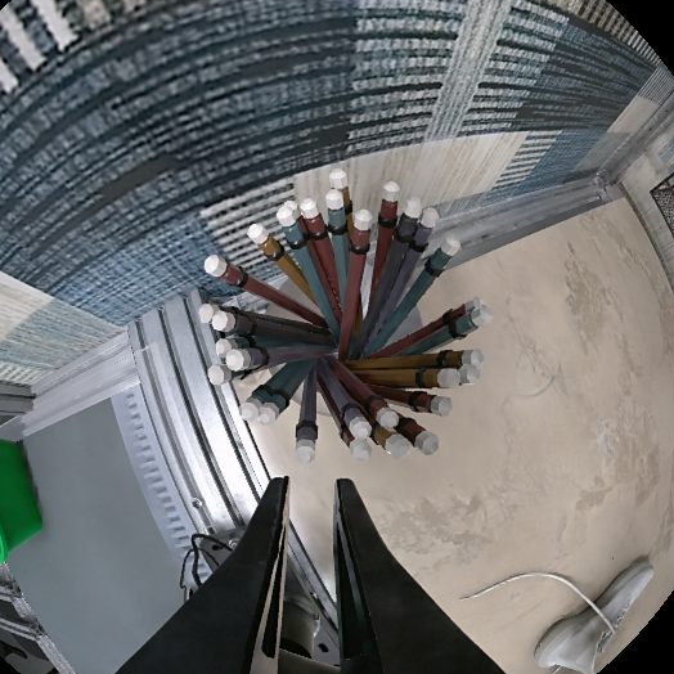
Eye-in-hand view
**Depth of the green tub at pixel (10, 508) from the viewer? Answer in a sentence.**
The photo places the green tub at pixel (10, 508) at a depth of 16.4 cm.

**Depth-wise, which is further back, point (382, 295) or the pen at pixel (305, 430)? Answer in a sentence.**
Of the two, point (382, 295) and the pen at pixel (305, 430), the farther is point (382, 295).

**Okay, point (153, 437) versus point (301, 378): which one's closer to the camera? Answer in a sentence.**
Between point (153, 437) and point (301, 378), the one more in the foreground is point (301, 378).

